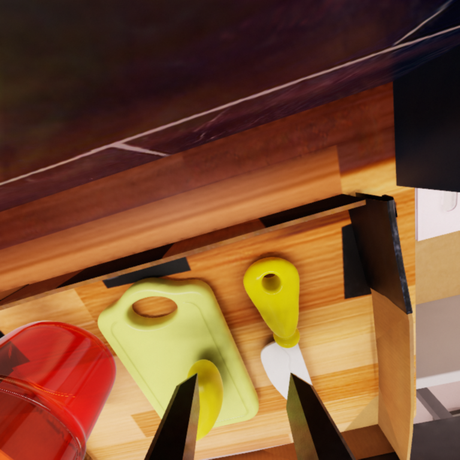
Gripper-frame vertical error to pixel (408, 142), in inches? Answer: 4.6 up
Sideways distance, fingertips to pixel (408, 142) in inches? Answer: 3.1 right
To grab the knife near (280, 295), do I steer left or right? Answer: right
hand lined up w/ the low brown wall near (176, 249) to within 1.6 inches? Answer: no
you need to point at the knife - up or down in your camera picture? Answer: up
